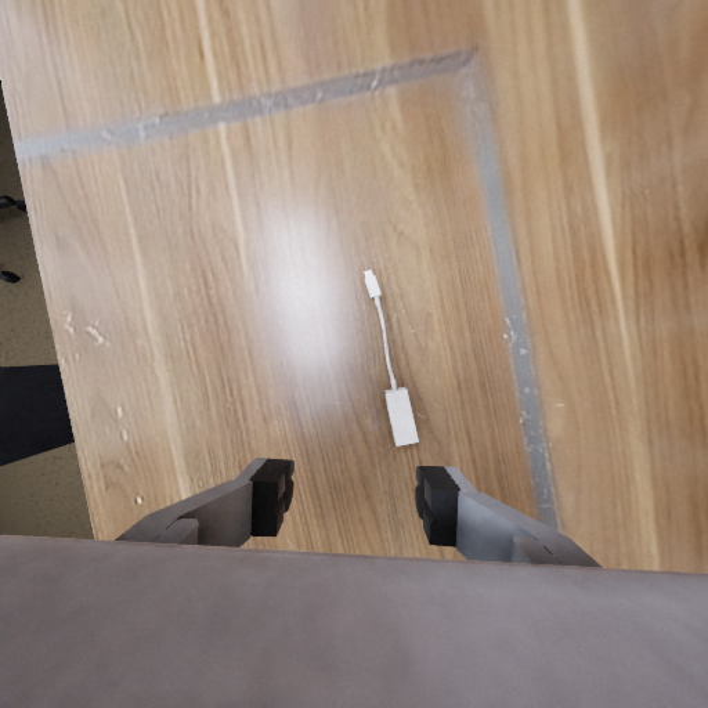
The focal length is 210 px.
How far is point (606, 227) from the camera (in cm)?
19.7
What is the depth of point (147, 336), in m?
0.210
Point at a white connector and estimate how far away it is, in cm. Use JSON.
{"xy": [398, 411], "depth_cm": 19.1}
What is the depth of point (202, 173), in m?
0.205
